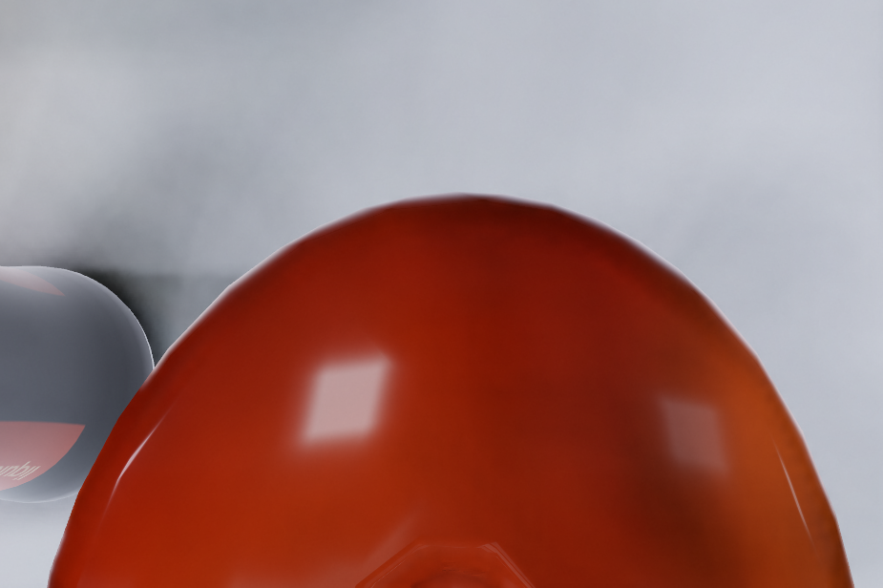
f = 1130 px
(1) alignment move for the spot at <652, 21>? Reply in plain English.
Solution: To center the spot at <652, 21> on the tool axis, the gripper moves 3.4 cm right and 1.1 cm up.
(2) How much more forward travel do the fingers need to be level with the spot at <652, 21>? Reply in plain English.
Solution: Projected onto the approach axis, the distance from the fingertips to the spot at <652, 21> comes to 14.3 cm.
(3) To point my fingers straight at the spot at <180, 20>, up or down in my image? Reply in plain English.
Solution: To aim directly at the spot at <180, 20>, the end effector must shift, in its own camera frame, up.
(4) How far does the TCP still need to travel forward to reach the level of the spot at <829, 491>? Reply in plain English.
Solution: Only counting the approach direction, the spot at <829, 491> is forward of the fingertip plane by 10.7 cm.
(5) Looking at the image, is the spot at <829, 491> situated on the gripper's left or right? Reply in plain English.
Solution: The side of the gripper that the spot at <829, 491> is on is the right.
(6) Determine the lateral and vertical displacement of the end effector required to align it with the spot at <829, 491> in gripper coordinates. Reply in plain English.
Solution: Aligning the claw with the spot at <829, 491> in the gripper's frame takes 6.2 cm right and 5.9 cm down.
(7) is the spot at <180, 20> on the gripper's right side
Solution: no
